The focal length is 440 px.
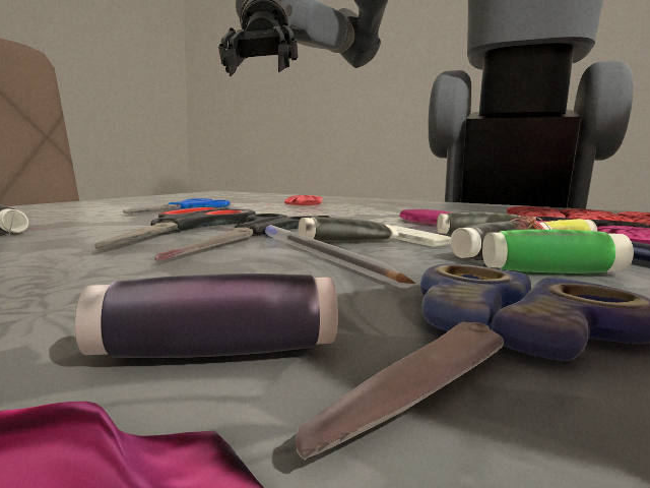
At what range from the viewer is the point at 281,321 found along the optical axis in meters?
0.100

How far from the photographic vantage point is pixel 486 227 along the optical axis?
0.738 ft

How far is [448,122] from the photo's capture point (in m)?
0.693

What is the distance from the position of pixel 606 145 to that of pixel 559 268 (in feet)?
1.817

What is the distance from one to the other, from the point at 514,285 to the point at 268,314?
86 mm

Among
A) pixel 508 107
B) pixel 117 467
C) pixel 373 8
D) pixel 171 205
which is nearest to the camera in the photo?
pixel 117 467

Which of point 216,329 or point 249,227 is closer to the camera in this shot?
point 216,329

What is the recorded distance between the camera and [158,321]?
0.094 meters

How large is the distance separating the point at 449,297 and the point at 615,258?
0.115 metres

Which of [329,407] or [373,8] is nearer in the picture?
[329,407]

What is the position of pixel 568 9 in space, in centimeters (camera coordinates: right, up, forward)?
(32.8, 31.7, 60.6)

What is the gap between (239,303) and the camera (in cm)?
9.8

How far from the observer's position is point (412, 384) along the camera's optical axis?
8.3 cm

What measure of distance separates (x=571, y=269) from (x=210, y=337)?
169 millimetres

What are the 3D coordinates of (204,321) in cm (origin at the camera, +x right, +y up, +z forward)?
(-2.7, -1.7, 9.6)

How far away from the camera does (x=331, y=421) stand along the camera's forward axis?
0.229 ft

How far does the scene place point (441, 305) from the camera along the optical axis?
0.123 metres
